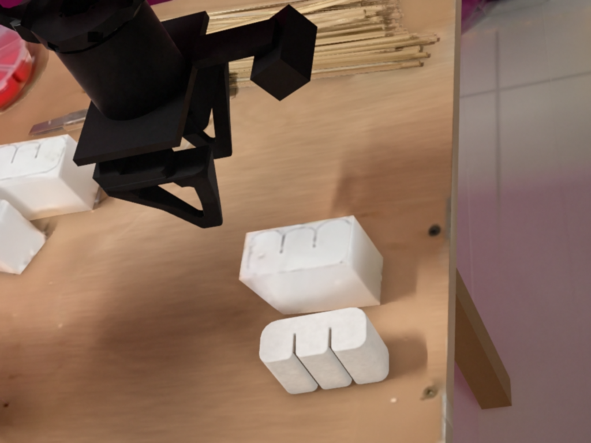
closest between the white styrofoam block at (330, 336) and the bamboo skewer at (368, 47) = white styrofoam block
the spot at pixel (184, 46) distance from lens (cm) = 60.8
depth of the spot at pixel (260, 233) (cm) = 69.7
